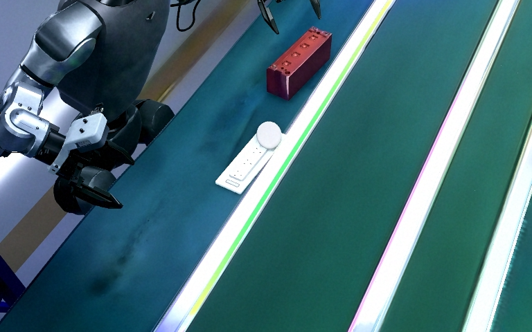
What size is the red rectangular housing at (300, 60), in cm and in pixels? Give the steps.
True span ≈ 19.0 cm
Edges: (269, 92), (329, 32)
Span in pixels = √((329 - 269)² + (92 - 32)²) = 85 px
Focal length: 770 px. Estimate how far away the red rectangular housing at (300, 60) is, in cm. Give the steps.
Depth = focal length · true span / span in pixels = 770 · 19.0 / 85 = 172.1 cm
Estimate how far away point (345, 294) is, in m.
1.284
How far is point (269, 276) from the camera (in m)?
1.307
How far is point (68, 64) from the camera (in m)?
1.205
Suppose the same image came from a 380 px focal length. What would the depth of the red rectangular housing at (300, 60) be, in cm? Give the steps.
Depth = focal length · true span / span in pixels = 380 · 19.0 / 85 = 84.9 cm
